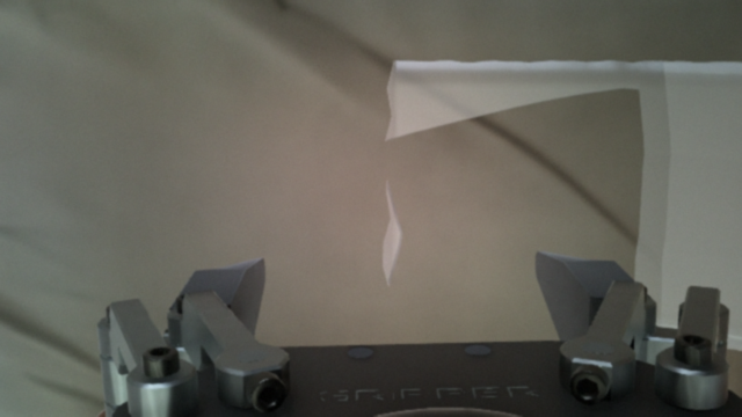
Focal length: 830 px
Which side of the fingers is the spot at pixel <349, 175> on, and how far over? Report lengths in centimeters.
left 1.6 centimeters
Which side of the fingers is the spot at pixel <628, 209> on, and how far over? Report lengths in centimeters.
right 8.6 centimeters
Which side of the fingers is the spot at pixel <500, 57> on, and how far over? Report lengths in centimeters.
right 3.9 centimeters
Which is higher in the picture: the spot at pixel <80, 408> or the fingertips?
the fingertips
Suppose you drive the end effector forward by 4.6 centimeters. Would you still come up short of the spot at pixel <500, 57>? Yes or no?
yes
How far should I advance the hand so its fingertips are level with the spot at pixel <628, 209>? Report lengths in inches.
2.7 inches
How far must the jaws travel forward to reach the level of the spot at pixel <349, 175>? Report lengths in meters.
0.092 meters
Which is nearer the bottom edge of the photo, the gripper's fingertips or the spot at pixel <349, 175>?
the gripper's fingertips
